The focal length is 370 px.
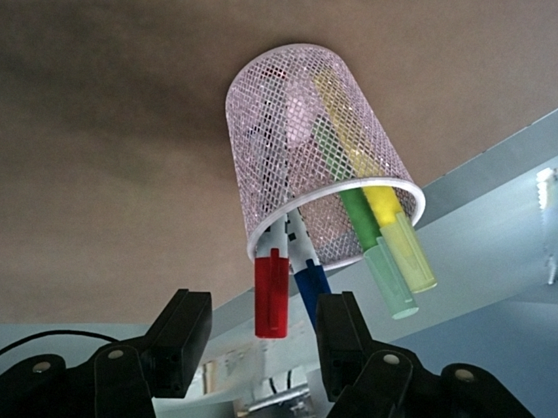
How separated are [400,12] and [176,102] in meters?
0.131

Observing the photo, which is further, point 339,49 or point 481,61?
point 481,61

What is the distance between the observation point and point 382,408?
0.083m

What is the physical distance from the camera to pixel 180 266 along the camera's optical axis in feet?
1.285

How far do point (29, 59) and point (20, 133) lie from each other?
5.1 cm

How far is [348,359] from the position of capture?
0.392 ft

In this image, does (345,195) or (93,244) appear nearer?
(345,195)

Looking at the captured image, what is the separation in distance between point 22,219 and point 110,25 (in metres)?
0.174

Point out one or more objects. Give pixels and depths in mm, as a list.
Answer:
- yellow highlighter (390, 225): 186 mm
- pink pen holder (303, 103): 171 mm

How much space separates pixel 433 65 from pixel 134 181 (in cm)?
21.3

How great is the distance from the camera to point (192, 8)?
17.0 cm

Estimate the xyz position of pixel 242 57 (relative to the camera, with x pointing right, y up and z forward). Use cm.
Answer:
(-2.0, 8.1, 19.7)

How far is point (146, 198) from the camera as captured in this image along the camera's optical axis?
0.280 meters

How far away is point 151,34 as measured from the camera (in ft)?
0.575

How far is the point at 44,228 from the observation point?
28.2 centimetres

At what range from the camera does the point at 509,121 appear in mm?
306

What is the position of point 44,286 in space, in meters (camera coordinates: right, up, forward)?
(-0.229, -0.076, 0.359)

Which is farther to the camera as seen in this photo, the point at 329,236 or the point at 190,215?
the point at 329,236
